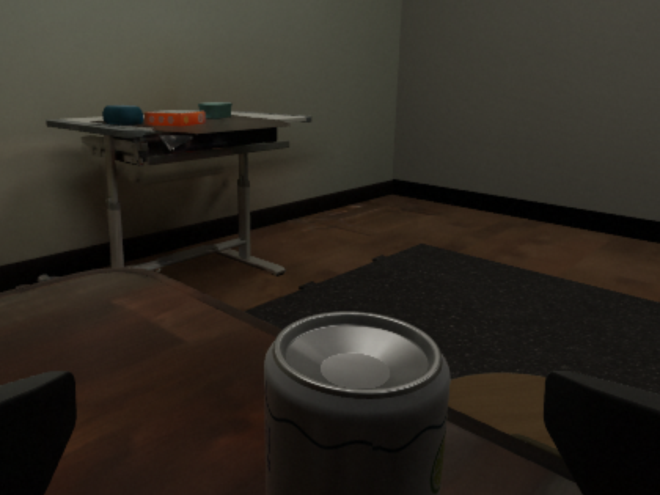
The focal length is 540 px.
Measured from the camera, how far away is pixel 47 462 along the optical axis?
3.39 inches

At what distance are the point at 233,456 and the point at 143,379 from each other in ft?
0.276

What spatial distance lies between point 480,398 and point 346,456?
25.36 inches

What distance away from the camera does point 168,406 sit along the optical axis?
274mm

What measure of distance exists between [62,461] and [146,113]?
167.8 centimetres

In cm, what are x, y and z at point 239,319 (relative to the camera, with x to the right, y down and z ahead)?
(-6.4, 5.1, 37.2)

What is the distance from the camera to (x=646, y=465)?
0.079 m

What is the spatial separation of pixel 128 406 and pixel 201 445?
0.052 m

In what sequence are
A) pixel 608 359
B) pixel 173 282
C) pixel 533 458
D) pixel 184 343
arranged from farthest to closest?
1. pixel 608 359
2. pixel 173 282
3. pixel 184 343
4. pixel 533 458

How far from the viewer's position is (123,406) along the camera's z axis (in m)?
0.272

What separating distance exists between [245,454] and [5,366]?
0.163 meters

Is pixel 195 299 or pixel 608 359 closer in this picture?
pixel 195 299

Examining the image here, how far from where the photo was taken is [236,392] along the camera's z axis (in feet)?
0.949

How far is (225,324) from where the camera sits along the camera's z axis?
1.197ft

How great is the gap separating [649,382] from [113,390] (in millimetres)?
1756

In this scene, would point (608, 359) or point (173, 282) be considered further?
point (608, 359)

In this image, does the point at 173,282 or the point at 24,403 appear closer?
the point at 24,403

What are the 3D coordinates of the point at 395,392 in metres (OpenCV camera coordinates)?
(0.015, 0.036, 0.136)

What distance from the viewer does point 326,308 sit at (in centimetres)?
207.4

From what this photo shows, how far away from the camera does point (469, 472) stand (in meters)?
0.241

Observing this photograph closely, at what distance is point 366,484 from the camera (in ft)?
0.456

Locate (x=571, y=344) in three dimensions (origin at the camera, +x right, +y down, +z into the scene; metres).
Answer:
(0.787, 0.322, 1.873)

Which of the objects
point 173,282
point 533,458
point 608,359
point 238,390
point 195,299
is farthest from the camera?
point 608,359
